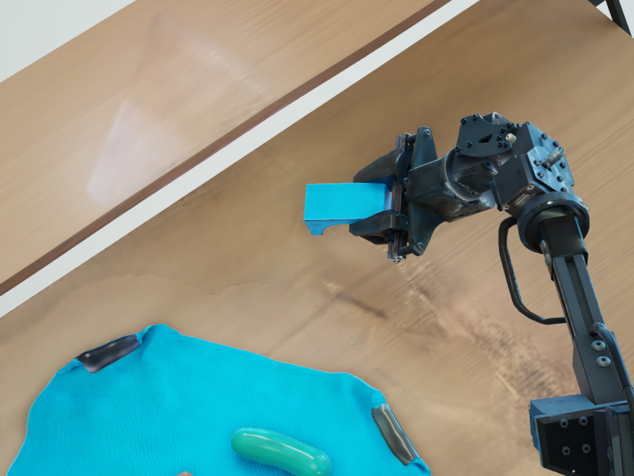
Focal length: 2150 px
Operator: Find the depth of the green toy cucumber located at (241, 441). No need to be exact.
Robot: 1.5 meters
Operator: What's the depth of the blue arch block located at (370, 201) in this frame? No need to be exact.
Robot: 1.6 meters
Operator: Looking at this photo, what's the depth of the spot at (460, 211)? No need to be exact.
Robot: 1.6 meters
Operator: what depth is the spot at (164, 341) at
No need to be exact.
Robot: 1.6 meters
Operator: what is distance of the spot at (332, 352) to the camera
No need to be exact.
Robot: 1.6 meters
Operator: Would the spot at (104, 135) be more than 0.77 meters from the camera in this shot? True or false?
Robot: true
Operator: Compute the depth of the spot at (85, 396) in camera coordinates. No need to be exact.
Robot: 1.6 meters
